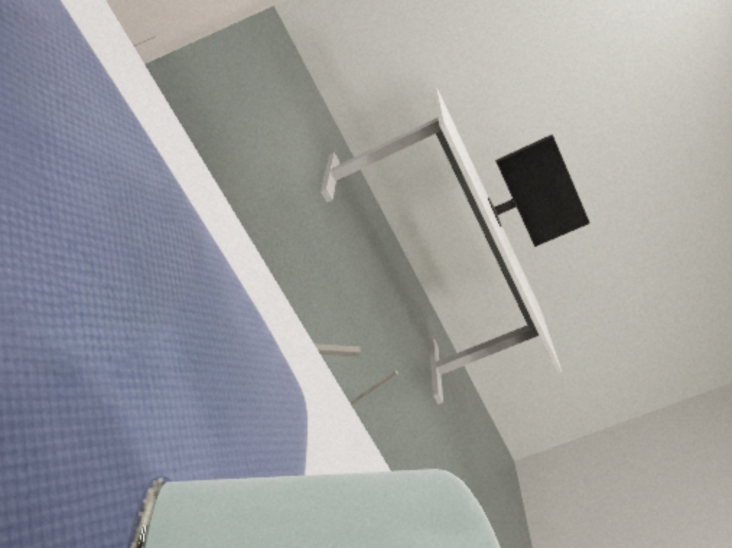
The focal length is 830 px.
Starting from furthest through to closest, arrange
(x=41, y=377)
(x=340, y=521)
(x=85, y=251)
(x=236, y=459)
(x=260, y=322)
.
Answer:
(x=260, y=322) → (x=236, y=459) → (x=85, y=251) → (x=41, y=377) → (x=340, y=521)

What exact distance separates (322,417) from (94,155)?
1.030 ft

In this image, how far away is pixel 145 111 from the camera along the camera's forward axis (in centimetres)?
60.5

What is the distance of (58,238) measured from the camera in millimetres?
399

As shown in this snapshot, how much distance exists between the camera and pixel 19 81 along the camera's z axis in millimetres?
425

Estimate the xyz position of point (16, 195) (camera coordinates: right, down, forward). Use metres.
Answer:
(-0.162, -0.037, 0.381)

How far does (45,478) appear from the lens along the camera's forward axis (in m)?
0.322

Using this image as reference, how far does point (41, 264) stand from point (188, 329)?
127 mm

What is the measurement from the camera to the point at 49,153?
1.392ft

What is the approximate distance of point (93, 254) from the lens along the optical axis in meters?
0.423

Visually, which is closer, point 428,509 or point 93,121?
point 428,509

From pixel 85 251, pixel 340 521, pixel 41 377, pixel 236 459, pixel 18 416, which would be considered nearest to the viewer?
pixel 340 521

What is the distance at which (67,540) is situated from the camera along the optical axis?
31.9 centimetres

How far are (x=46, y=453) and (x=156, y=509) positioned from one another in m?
0.138

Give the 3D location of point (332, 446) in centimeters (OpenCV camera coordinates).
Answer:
(-2.8, 14.3, 68.5)

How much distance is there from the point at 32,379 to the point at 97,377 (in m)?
0.046

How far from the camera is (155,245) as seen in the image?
0.494 meters

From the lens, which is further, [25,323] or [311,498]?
[25,323]

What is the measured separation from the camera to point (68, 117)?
45.9 centimetres

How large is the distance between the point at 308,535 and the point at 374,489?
0.095 feet

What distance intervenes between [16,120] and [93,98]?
0.095 m

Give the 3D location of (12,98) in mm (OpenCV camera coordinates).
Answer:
(-178, -88, 412)

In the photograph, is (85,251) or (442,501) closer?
(442,501)
